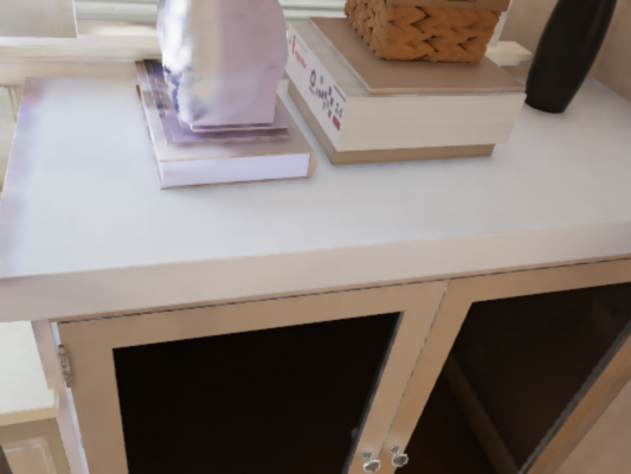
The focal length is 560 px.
In this image, the depth of the cupboard door located at (x=574, y=325) is roughly 97.3 centimeters.
The straight-line distance between the reading material located at (x=158, y=66) and the cupboard door located at (x=574, y=325) is 80.3 centimeters.
Seen from the camera, the brown book located at (x=472, y=79) lies at a depth of 74.7 centimeters.
Along the camera's viewing axis, the reading material located at (x=158, y=66) is 82.1 centimeters out.
Pixel (x=300, y=302) has a depth from the camera of 71.3 centimeters.
